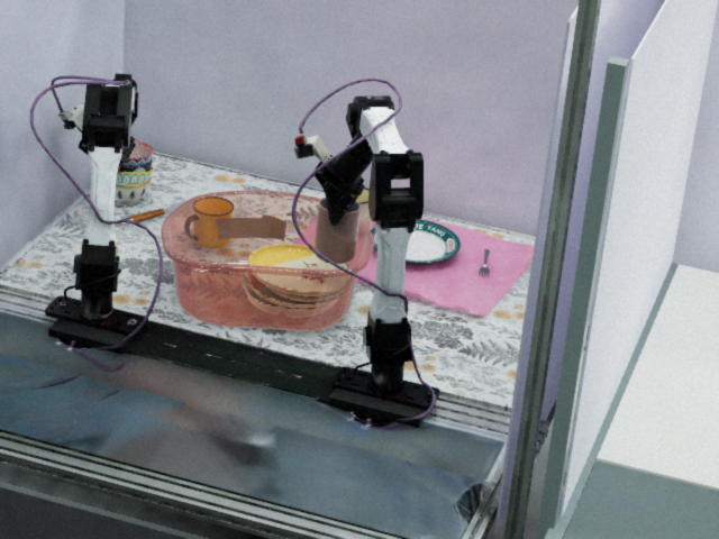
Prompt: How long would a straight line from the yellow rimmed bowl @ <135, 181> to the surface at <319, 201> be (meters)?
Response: 0.57 m.

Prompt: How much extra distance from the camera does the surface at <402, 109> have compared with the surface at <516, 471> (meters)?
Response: 0.99 m.

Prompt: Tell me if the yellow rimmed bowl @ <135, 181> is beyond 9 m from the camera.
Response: No.

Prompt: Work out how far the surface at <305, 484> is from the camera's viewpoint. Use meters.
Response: 3.57 m.

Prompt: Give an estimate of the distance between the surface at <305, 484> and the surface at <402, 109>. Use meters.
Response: 1.18 m.

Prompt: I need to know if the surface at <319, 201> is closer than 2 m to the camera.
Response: No.

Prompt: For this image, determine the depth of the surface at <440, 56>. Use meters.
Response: 4.38 m.

